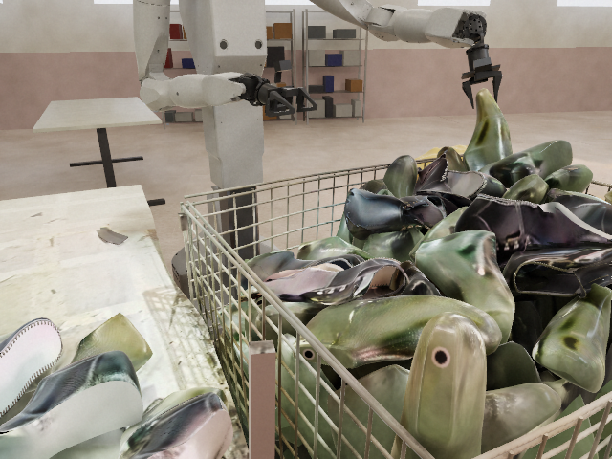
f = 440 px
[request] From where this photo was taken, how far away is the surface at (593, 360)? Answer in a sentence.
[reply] I'd estimate 555 millimeters.
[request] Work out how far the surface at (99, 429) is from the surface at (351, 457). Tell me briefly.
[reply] Approximately 384 millimeters.
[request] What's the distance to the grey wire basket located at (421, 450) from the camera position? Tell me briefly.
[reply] 388 millimeters, roughly.
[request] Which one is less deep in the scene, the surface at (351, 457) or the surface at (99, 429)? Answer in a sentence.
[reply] That's the surface at (351, 457).
